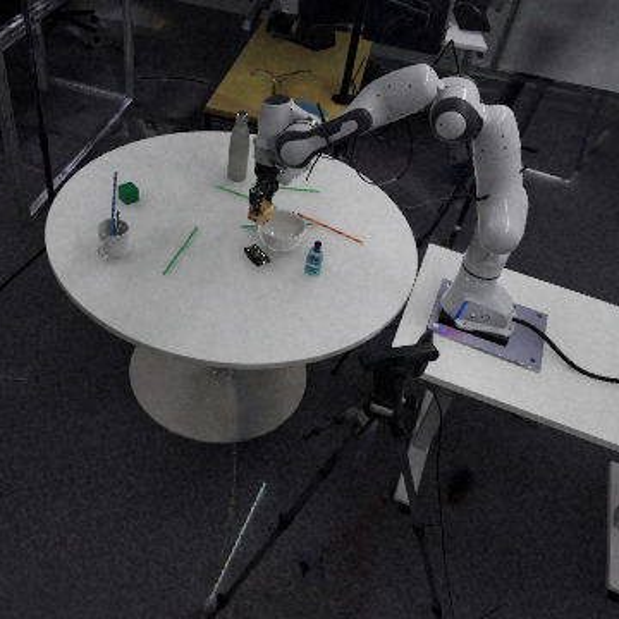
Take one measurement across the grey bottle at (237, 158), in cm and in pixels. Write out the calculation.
True span ~ 20.8 cm
Opposite edges: (236, 181), (241, 124)
Span in pixels = sqrt((241 - 236)**2 + (181 - 124)**2) = 57 px
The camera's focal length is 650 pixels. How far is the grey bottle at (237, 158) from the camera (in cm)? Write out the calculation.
Depth = focal length * true span / span in pixels = 650 * 20.8 / 57 = 237.2 cm
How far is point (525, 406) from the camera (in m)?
1.72
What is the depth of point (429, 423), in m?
2.25
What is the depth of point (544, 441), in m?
2.57
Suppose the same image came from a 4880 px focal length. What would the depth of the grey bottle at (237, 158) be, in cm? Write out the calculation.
Depth = focal length * true span / span in pixels = 4880 * 20.8 / 57 = 1780.8 cm
